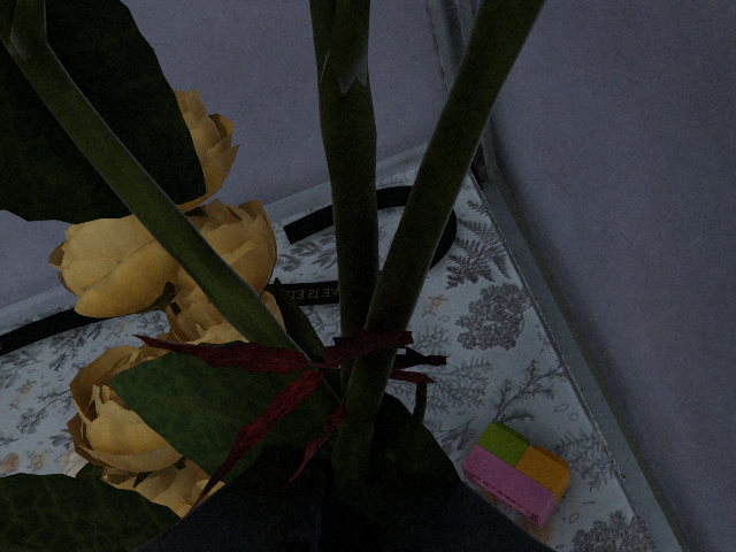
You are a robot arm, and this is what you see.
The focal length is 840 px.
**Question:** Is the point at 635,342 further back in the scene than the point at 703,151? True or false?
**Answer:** True

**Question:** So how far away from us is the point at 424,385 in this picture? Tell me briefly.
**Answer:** Maybe 98 mm.

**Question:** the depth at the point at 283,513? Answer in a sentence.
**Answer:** That's 89 mm.

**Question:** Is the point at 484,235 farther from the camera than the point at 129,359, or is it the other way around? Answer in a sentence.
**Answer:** The more distant is the point at 484,235.

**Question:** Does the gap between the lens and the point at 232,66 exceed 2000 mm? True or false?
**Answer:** False

